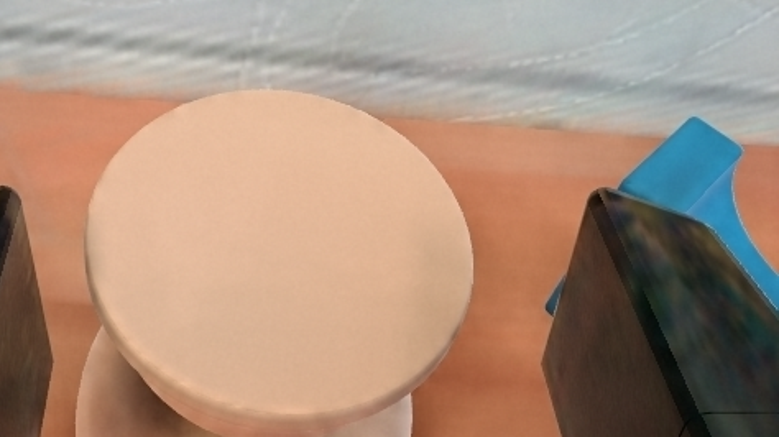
The gripper's remaining advance to be level with pixel x=692, y=119 is 4.9 centimetres.
The gripper's remaining advance to be level with pixel x=110, y=237 is 0.7 centimetres.
The gripper's remaining advance to be level with pixel x=319, y=112 is 2.6 centimetres.
